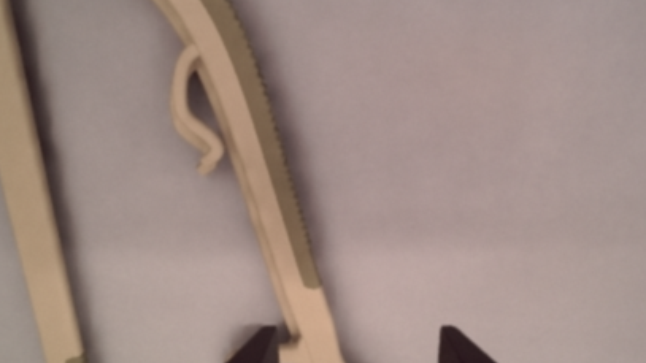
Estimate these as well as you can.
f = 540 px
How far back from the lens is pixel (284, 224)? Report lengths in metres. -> It's about 0.146 metres away.
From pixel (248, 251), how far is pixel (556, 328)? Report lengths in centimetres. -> Around 9.9 centimetres.
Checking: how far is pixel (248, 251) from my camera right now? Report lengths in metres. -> Approximately 0.163 metres.
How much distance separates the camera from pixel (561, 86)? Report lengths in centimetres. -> Roughly 13.9 centimetres.
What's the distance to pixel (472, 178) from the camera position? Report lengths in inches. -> Somewhere near 5.9 inches.
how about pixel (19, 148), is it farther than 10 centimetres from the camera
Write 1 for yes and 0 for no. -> 1
